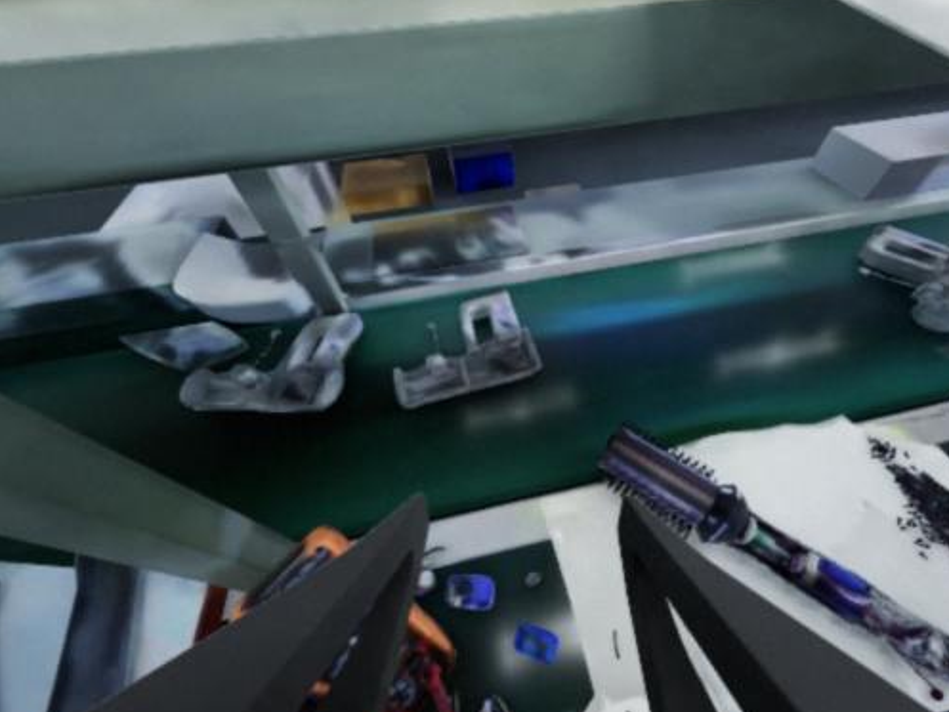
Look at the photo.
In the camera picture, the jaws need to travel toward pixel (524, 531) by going down.
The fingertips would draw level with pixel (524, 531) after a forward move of 23.5 cm.
